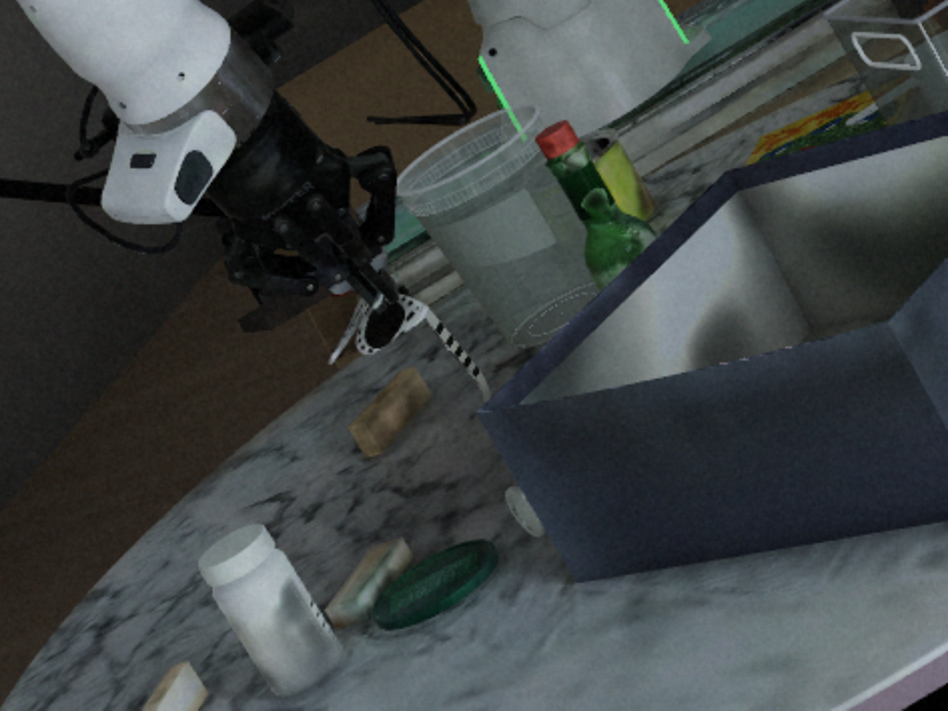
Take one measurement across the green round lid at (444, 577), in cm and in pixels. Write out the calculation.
Physical span: about 8.6 cm
Endpoints: (375, 624), (494, 544)
Span in pixels = sqrt((494 - 375)^2 + (624 - 544)^2) = 143 px
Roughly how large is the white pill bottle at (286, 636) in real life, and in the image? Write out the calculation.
Physical span: about 7.9 cm
Endpoints: (247, 573), (316, 683)
Span in pixels = sqrt((316 - 247)^2 + (683 - 573)^2) = 130 px
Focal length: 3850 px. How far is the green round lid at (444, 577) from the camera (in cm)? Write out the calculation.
Depth = focal length * physical span / span in pixels = 3850 * 8.6 / 143 = 231.5 cm
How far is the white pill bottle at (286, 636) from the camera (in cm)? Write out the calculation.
Depth = focal length * physical span / span in pixels = 3850 * 7.9 / 130 = 234.0 cm
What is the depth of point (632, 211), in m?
2.741
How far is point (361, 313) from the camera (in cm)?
248.5
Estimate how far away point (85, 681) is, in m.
2.504
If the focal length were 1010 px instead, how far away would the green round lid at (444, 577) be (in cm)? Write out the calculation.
Depth = focal length * physical span / span in pixels = 1010 * 8.6 / 143 = 60.7 cm
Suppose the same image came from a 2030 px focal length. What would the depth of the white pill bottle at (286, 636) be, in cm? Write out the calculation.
Depth = focal length * physical span / span in pixels = 2030 * 7.9 / 130 = 123.4 cm
